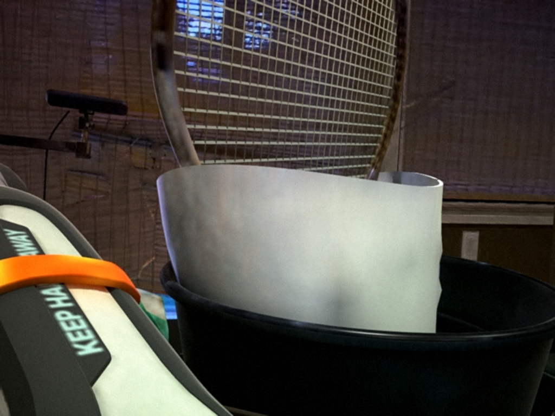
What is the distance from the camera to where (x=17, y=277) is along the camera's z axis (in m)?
0.16

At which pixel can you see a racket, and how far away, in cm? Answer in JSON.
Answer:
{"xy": [163, 38], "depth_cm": 22.9}

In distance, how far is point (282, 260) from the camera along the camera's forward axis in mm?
244

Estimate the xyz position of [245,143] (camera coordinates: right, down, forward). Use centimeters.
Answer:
(-2.1, -4.1, 29.7)

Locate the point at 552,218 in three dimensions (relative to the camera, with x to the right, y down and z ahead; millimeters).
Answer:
(1100, 40, 1865)

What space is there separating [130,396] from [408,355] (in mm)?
128

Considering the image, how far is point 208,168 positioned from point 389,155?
5.059 ft

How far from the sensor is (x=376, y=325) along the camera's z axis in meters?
0.26

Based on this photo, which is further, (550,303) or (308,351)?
(550,303)

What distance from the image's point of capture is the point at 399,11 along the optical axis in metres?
0.44

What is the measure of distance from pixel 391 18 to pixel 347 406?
167.7cm

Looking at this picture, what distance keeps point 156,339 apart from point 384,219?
0.14m

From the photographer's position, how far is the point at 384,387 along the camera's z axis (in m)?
0.22

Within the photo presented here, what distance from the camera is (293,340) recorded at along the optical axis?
22.3 cm

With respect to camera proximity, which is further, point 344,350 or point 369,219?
point 369,219

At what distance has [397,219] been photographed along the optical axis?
0.27 m

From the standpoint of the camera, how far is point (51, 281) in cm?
17.2

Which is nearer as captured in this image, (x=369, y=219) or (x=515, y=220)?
(x=369, y=219)
